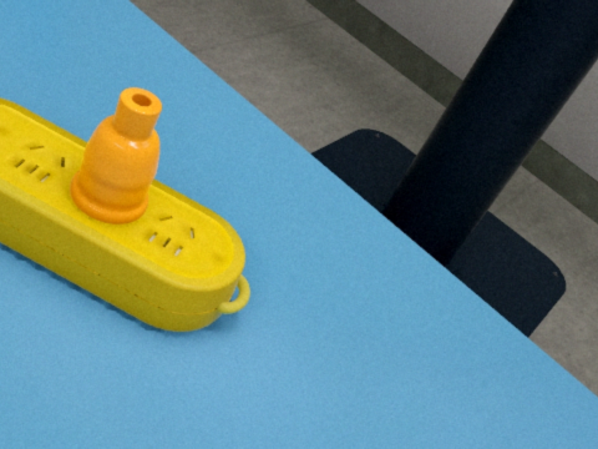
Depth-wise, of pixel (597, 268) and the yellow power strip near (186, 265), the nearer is the yellow power strip near (186, 265).
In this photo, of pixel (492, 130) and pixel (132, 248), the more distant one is pixel (492, 130).
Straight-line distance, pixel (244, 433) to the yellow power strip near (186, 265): 2.9 inches.
